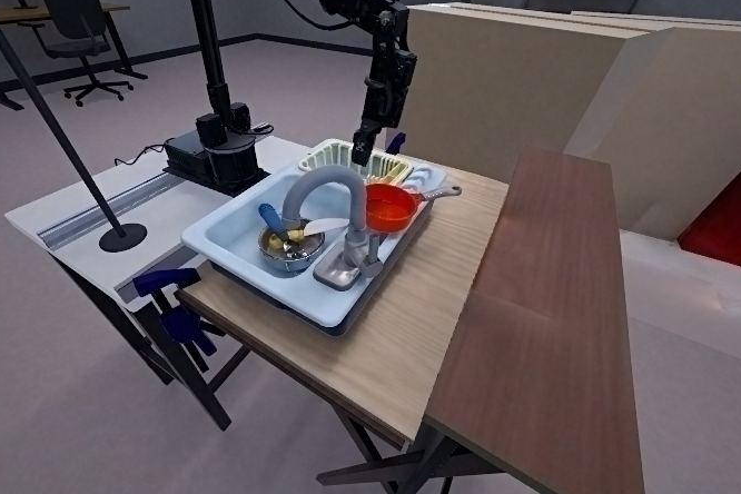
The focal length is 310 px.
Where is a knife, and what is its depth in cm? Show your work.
Pixel: (296, 237)
Endpoints: (289, 236), (343, 219)
Size in the image = sqrt((343 - 289)^2 + (236 - 219)^2) = 57 px
Physical size: about 8.9 cm
Depth = focal length * physical size / size in the image = 310 * 8.9 / 57 = 48.4 cm
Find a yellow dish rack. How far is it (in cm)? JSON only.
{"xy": [399, 169], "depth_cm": 59.1}
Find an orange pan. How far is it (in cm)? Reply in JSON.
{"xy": [389, 201], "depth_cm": 49.0}
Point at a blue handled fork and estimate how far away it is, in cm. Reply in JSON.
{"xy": [268, 214], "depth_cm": 48.6}
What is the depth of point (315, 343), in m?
0.403
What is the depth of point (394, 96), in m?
0.376
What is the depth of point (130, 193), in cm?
60.4
